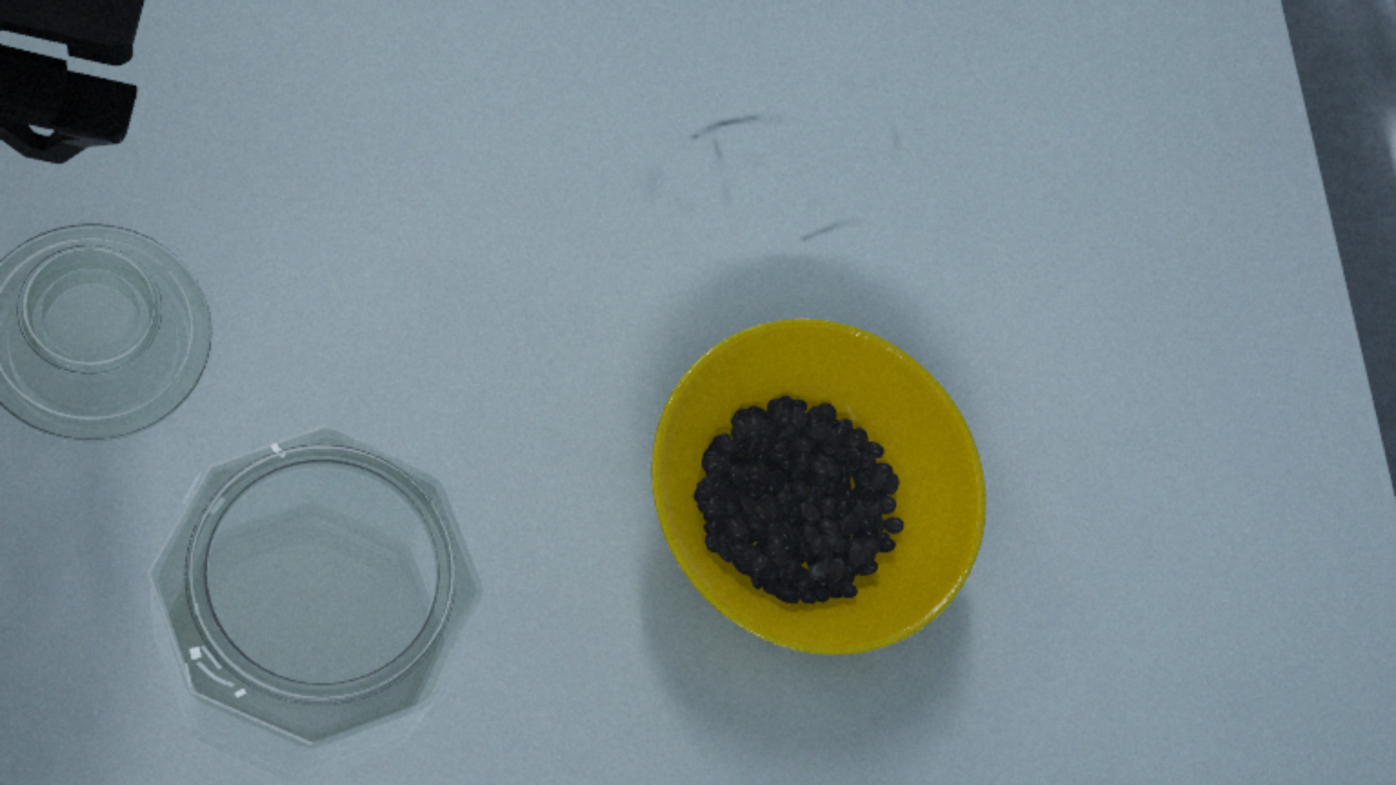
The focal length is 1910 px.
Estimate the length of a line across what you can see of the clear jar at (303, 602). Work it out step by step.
True size ≈ 11.2 cm
Edges: (167, 539), (448, 670)
Size in the image = √((448 − 167)² + (670 − 539)²) = 310 px
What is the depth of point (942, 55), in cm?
97.8
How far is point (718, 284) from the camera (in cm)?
90.3
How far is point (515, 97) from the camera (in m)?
0.909
